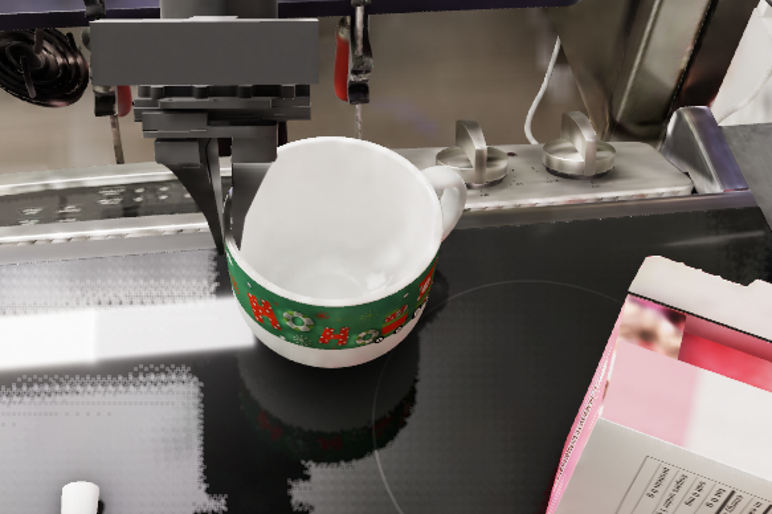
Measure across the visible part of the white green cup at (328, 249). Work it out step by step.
Actual size ≈ 13.3 cm
Endpoints: (292, 360), (365, 141)
Size in the image = sqrt((365 - 292)^2 + (360 - 141)^2) = 231 px
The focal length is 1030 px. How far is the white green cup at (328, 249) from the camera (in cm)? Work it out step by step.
Depth = focal length * actual size / size in the image = 1030 * 13.3 / 231 = 59.3 cm
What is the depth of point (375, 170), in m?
0.611
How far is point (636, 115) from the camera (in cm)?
182.1
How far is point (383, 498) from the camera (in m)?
0.555
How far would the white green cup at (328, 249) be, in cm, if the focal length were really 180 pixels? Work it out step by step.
Depth = focal length * actual size / size in the image = 180 * 13.3 / 231 = 10.4 cm
